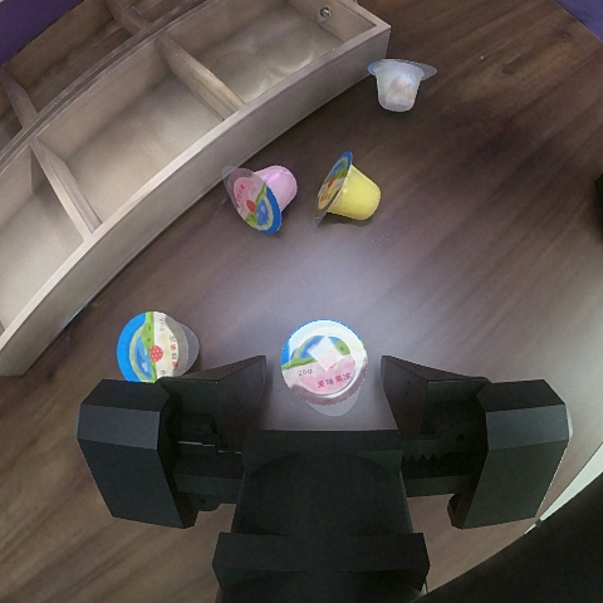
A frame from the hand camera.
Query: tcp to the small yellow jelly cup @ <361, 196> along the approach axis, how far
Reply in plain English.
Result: Looks like 2.3 inches.
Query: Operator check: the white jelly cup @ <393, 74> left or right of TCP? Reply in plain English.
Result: Right, as far as I can tell.
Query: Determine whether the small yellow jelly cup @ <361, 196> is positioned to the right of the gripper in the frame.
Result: yes
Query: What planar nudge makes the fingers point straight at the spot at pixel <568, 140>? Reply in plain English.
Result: Move 8.7 inches to the right and 5.7 inches up to align with the spot at pixel <568, 140>.
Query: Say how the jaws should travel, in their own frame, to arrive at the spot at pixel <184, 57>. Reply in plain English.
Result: In the gripper's frame, the offset from the fingertips to the spot at pixel <184, 57> is 4.1 inches to the left, 7.7 inches up and 3.9 inches forward.
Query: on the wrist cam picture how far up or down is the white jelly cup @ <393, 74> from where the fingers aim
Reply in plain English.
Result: The white jelly cup @ <393, 74> is 6.9 inches up.
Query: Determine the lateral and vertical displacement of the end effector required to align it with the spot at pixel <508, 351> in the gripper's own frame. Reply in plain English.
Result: To center the spot at pixel <508, 351> on the tool axis, the gripper moves 5.1 inches to the right and 0.6 inches down.
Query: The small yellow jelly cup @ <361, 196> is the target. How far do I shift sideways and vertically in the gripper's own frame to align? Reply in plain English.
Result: The alignment correction needed for the small yellow jelly cup @ <361, 196> in the tool frame is 0.9 inches to the right and 3.3 inches up.
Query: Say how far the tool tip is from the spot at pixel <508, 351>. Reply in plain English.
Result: approx 5.4 inches
